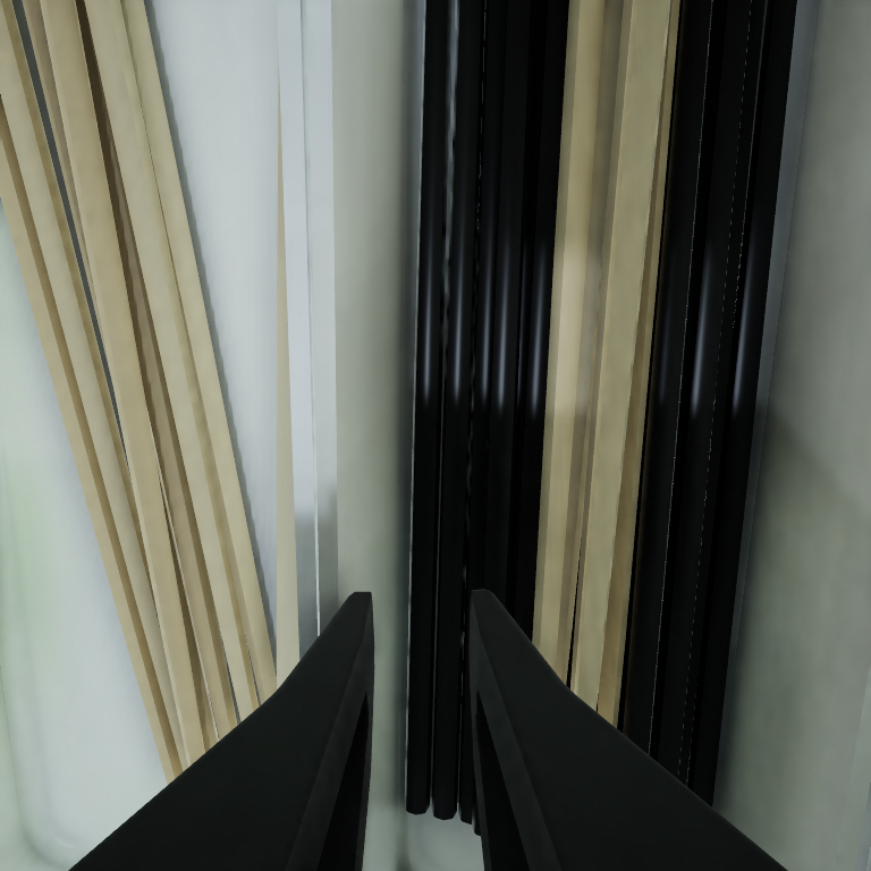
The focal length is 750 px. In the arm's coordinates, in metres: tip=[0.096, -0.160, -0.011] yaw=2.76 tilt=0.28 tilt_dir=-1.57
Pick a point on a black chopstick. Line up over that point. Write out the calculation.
Black chopstick: pixel (454, 357)
Going straight down, the gripper lands at: (441, 530)
Error right in the image ~ 0.003 m
Error up in the image ~ 0.037 m
Image right, in the arm's axes = (cos(yaw), sin(yaw)) = (cos(2.76), sin(2.76)) = (-0.928, 0.372)
Image up, in the arm's axes = (-sin(yaw), cos(yaw)) = (-0.372, -0.928)
Move = error right * image right + error up * image up = 0.003 * (-0.928, 0.372) + 0.037 * (-0.372, -0.928) = (-0.017, -0.033) m
Goal = tip + move = (0.096, -0.160) + (-0.017, -0.033) = (0.079, -0.193) m
Length of the move = sqrt((-0.017)**2 + (-0.033)**2) = 0.037 m
Already lined up (within 0.02 m)? 0.037 >= 0.02, so no
